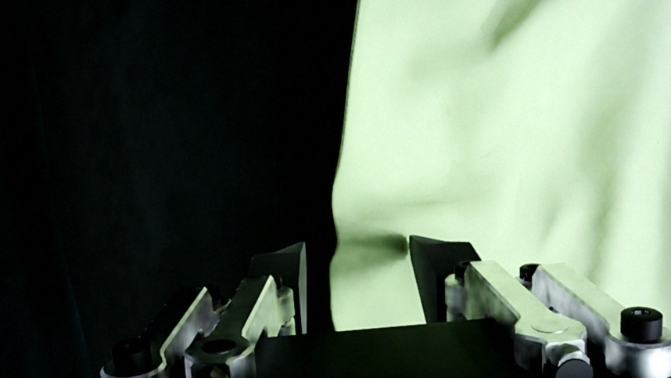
### Quick sanity check: the spot at pixel <609, 120> more than 130 millimetres out from the camera? Answer in JSON.
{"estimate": true}

### Quick sanity check: the spot at pixel <451, 22> more than 100 millimetres out from the camera? Answer in JSON.
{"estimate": true}

### Quick sanity check: the spot at pixel <602, 12> more than 190 millimetres out from the camera? Answer in JSON.
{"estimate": true}

### Quick sanity check: the spot at pixel <586, 18> more than 100 millimetres out from the camera? Answer in JSON.
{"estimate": true}

### Quick sanity check: the spot at pixel <633, 75> more than 670 millimetres out from the camera? Answer in JSON.
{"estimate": false}

### Quick sanity check: the spot at pixel <392, 35> more than 500 millimetres out from the camera? Answer in JSON.
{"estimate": false}

### Let me know the depth of the spot at pixel <633, 205>. Answer in mm. Answer in JSON.
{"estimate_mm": 264}

